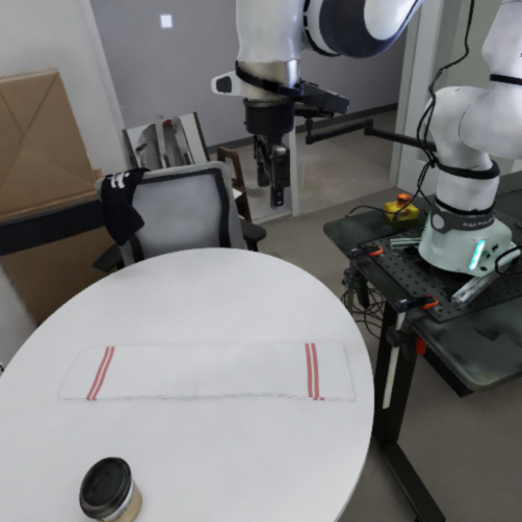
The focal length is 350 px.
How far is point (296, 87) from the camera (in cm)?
48.8
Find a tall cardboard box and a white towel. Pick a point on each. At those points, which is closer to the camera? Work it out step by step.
Tall cardboard box: pixel (29, 124), depth ≈ 151.5 cm
White towel: pixel (90, 376), depth ≈ 85.1 cm
Comparison: 85.1 < 151.5
Answer: white towel
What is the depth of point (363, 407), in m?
0.73
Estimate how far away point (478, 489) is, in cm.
119.0
